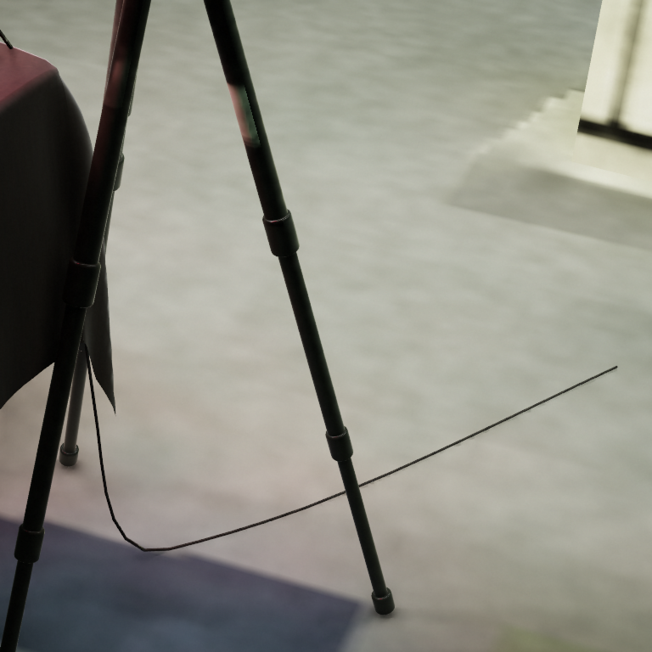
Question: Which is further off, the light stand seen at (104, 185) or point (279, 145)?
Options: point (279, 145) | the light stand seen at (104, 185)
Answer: point (279, 145)

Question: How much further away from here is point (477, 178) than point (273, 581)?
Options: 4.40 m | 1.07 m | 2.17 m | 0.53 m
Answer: 1.07 m

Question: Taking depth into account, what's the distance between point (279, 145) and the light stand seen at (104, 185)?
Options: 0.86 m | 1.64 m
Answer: 1.64 m

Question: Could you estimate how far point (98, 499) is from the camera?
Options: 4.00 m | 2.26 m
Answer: 2.26 m

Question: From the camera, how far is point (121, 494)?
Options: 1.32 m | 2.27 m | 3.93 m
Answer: 2.27 m

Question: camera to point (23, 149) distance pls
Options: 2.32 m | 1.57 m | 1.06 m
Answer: 1.57 m

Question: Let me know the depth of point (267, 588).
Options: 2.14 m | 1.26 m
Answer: 2.14 m

